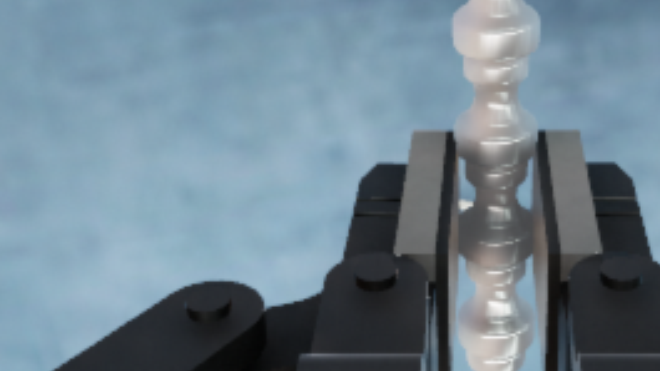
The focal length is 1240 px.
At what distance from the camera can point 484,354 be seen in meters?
0.189

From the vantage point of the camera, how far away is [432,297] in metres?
0.150

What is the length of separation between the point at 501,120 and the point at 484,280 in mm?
26

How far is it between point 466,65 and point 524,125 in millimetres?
12

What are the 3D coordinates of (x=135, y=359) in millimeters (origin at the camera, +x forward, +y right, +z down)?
(135, -20, 18)

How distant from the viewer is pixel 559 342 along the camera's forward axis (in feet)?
0.505

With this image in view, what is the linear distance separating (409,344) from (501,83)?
0.159 feet

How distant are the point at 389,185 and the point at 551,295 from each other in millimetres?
33

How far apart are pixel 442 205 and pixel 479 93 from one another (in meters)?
0.020

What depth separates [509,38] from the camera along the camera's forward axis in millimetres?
163

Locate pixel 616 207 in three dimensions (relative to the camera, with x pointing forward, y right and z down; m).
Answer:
(0.165, 0.039, 0.003)

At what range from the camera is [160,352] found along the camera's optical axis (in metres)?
0.136

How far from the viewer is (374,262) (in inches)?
5.72

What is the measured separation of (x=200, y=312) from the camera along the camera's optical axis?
0.139 meters

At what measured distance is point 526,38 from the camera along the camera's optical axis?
16.5cm

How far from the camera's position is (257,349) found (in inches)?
5.54

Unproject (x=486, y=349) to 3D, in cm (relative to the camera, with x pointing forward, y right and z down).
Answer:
(18.8, 2.4, 2.5)

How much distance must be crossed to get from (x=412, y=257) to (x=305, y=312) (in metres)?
0.014
